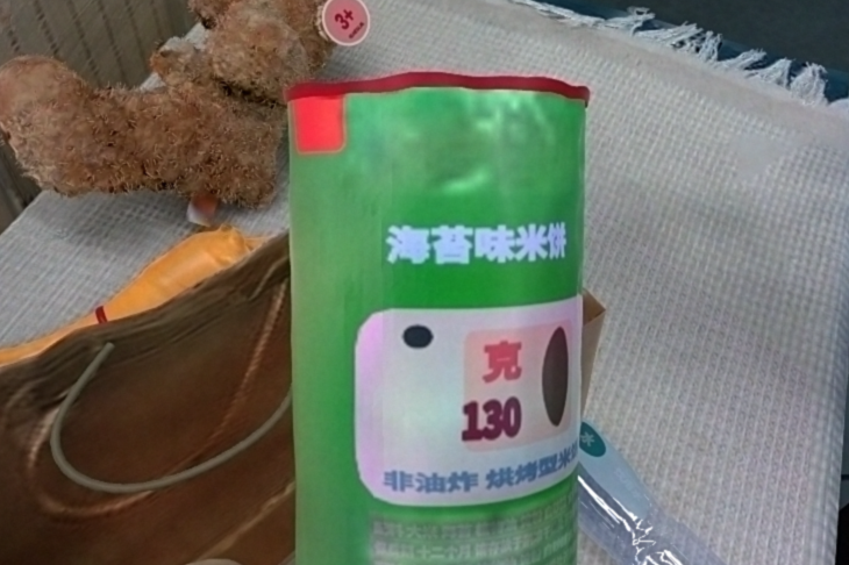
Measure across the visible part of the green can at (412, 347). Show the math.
True span ≈ 5.8 cm
Edge pixels: (291, 347), (581, 347)
Span in pixels = 581 - 291 = 290 px
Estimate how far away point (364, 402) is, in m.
0.150
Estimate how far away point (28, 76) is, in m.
0.577
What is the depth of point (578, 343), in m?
0.167
